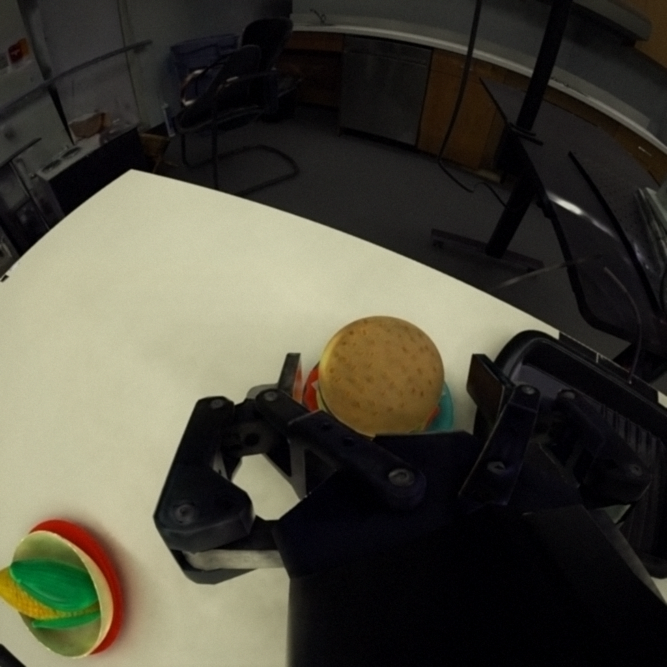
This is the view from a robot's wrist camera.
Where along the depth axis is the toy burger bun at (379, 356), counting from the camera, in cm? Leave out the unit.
15.7

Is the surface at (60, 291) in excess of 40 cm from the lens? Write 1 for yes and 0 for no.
0

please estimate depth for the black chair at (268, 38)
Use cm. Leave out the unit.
124.0

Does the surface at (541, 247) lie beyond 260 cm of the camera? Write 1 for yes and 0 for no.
0

